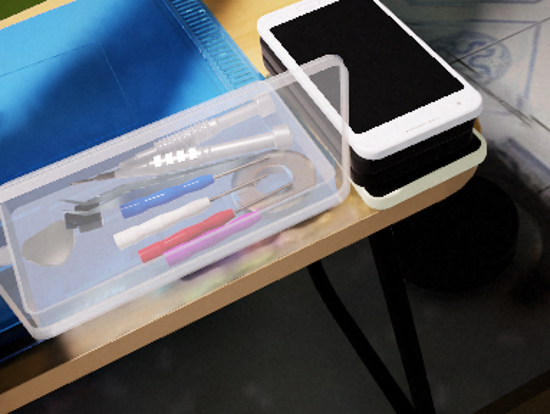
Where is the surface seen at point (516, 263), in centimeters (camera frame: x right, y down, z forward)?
(28.3, 6.7, 91.1)

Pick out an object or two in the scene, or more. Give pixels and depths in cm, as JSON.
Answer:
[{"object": "white phone", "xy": [384, 97], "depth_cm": 42.3}, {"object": "clear plastic tool box", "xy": [106, 207], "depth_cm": 33.4}, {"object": "black slab", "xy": [458, 144], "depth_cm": 42.7}]

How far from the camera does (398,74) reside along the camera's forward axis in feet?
1.424

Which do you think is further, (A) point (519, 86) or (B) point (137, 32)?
(A) point (519, 86)

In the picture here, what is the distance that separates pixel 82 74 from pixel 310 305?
0.460 meters

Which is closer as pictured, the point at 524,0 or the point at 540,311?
the point at 540,311

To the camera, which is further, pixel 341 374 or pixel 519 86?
pixel 519 86

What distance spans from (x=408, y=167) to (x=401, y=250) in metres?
0.473

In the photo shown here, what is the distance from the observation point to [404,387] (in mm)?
827

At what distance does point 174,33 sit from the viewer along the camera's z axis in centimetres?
57.4

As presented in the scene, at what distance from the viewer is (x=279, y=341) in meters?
0.898

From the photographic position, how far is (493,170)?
102.4 centimetres

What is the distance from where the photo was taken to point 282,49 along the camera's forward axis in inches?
18.40

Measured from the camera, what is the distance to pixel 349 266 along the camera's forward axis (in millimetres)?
955

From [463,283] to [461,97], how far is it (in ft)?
1.623

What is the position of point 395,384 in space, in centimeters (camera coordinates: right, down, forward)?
(12.5, 18.4, 81.1)

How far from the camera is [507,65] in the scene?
1.172 m

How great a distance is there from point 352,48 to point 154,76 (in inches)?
6.07
